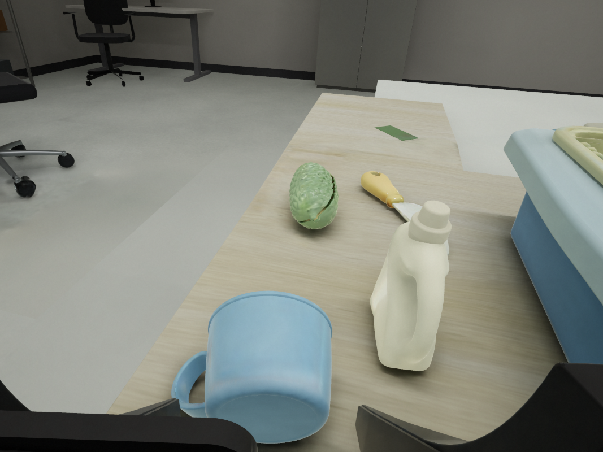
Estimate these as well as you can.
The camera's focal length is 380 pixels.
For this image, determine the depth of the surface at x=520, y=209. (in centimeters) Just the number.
31.1
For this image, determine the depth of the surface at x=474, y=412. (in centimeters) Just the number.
18.7
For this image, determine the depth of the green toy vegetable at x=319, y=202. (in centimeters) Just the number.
29.4
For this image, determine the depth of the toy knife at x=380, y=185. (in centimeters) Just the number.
36.6
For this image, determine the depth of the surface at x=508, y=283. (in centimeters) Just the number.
27.5
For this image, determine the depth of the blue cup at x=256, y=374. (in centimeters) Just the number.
13.6
